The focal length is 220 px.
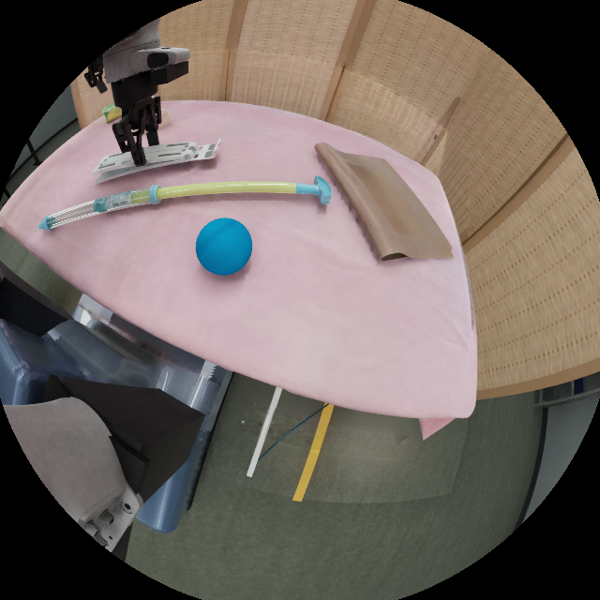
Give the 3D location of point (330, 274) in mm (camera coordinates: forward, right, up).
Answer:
(270, 38, 32)

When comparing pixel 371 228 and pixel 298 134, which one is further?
pixel 298 134

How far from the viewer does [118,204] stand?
0.23m

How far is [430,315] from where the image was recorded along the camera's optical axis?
28.1cm

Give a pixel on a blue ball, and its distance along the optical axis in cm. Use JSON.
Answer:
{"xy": [233, 251], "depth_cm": 19.9}

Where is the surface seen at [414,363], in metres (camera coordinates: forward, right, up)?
(0.245, 0.148, -0.081)

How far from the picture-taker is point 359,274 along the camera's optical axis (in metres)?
0.28

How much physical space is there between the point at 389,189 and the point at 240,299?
1.216ft

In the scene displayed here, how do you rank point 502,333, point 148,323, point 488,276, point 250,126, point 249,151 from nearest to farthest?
1. point 148,323
2. point 249,151
3. point 250,126
4. point 502,333
5. point 488,276

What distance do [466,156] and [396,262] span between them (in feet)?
2.42

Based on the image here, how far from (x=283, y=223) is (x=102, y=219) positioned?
0.30 meters

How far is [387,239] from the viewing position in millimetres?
284

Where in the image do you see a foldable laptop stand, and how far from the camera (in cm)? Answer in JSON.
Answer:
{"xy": [155, 155], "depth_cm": 26.5}

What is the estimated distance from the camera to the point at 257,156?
13.81 inches

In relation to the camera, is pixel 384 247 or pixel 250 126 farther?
pixel 250 126

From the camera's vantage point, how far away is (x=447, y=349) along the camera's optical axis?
0.27 metres

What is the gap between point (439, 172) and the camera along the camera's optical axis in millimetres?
704

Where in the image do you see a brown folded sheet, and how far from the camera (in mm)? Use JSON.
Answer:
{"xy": [406, 215], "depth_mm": 359}

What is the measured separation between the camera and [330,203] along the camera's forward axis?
329 millimetres

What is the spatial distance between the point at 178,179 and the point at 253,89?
2.544ft
